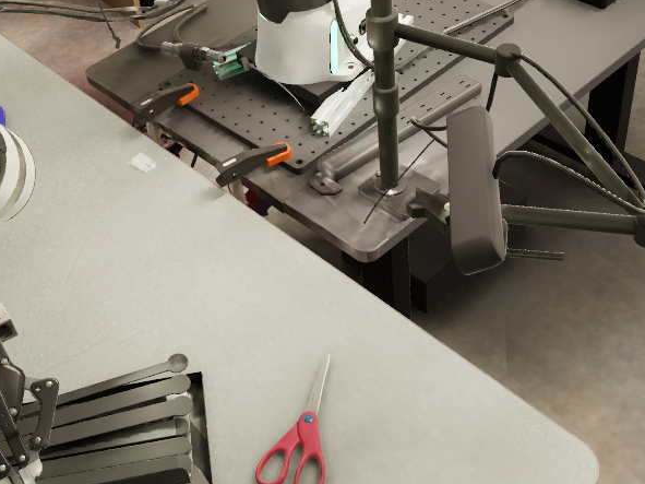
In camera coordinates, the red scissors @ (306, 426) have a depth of 101 centimeters.
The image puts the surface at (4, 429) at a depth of 81 centimeters.
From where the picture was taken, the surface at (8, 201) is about 83 centimeters away.
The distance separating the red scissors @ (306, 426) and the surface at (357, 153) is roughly 41 centimeters.
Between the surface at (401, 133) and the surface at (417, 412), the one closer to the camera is the surface at (417, 412).
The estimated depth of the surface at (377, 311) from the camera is 113 centimeters.
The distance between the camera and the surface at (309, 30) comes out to 130 centimeters.
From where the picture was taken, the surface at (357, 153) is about 128 centimeters away.
